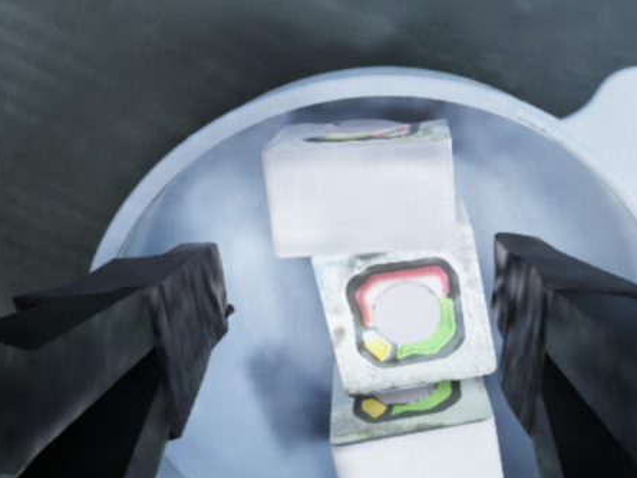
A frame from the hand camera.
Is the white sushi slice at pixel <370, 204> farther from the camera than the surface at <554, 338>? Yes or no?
yes
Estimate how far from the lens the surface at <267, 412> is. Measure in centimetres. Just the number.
20.0
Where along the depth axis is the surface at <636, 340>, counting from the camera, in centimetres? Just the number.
7.5
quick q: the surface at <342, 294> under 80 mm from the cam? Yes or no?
no
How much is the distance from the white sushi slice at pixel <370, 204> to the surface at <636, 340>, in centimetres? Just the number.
7.4
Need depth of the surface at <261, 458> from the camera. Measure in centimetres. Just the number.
19.4
